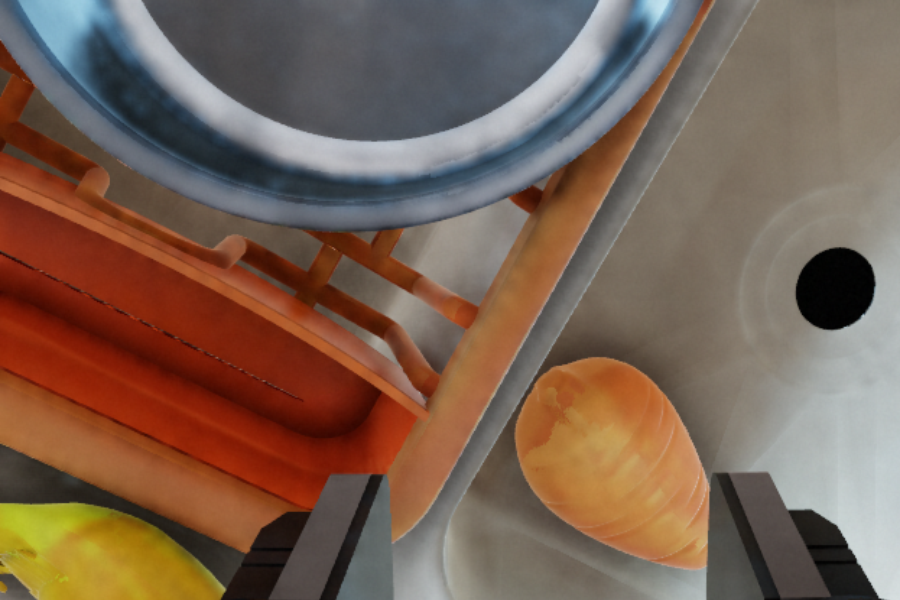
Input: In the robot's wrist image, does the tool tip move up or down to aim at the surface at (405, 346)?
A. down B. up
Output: B. up
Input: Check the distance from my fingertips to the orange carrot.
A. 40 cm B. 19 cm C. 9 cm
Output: C. 9 cm
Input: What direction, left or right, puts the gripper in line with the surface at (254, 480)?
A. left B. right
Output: A. left
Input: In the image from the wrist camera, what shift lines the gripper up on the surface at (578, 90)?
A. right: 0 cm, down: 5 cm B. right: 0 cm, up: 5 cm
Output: B. right: 0 cm, up: 5 cm
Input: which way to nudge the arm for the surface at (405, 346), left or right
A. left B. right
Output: A. left
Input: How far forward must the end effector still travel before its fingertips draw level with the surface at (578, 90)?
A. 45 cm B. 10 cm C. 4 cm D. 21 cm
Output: C. 4 cm
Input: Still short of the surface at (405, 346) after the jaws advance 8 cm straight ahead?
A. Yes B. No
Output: B. No
